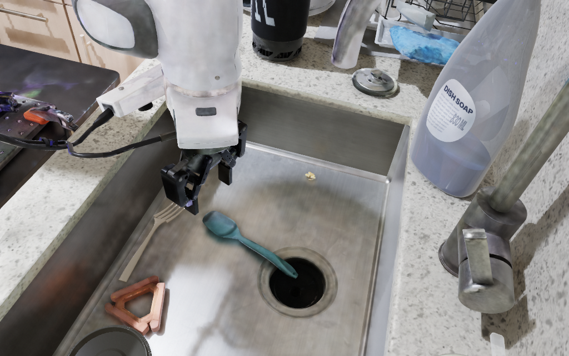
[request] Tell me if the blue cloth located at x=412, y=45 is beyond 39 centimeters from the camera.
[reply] yes
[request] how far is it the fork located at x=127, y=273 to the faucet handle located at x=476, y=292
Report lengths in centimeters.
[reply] about 47.7 centimeters
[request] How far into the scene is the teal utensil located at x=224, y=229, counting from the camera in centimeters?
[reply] about 71.3 centimeters
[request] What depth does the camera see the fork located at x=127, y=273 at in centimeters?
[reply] about 64.0 centimeters
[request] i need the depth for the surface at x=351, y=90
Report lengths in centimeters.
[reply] about 75.0 centimeters
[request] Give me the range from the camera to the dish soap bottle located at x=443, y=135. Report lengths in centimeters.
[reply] about 56.4 centimeters
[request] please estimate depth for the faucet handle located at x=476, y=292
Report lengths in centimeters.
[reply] about 41.5 centimeters
